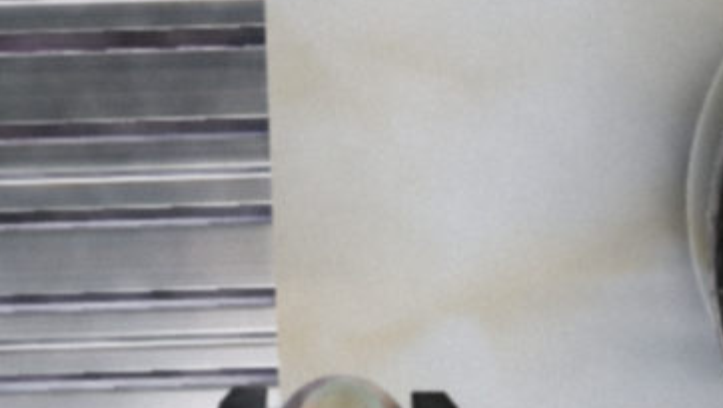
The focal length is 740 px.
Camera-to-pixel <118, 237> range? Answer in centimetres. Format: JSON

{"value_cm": 33.6}

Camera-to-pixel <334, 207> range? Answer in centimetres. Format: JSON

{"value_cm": 33.5}

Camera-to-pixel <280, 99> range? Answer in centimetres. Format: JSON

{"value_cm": 32.0}

